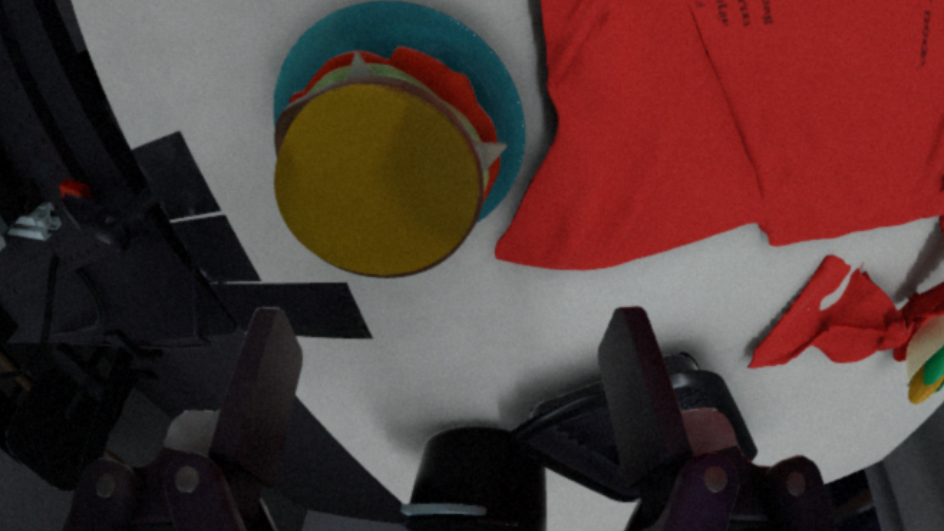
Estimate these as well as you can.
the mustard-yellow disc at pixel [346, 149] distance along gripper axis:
3 cm
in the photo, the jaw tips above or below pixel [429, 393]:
above
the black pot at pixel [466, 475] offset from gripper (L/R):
1 cm to the right
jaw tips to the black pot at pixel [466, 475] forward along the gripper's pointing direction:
2 cm
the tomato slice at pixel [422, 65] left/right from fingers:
1 cm to the left
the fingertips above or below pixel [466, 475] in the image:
above
